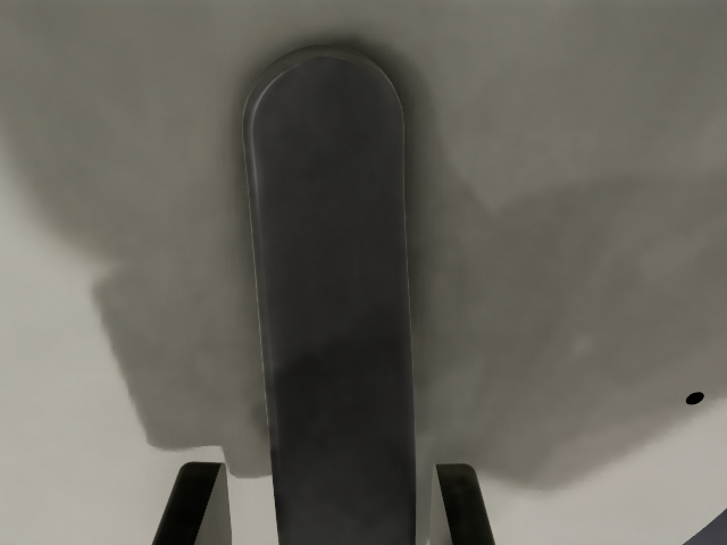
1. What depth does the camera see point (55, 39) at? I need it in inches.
4.0 inches.
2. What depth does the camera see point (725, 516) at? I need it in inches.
8.4 inches.
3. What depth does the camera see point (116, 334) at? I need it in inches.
5.2 inches.
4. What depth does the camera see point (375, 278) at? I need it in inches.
4.5 inches.
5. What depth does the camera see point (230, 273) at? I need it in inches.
5.0 inches.
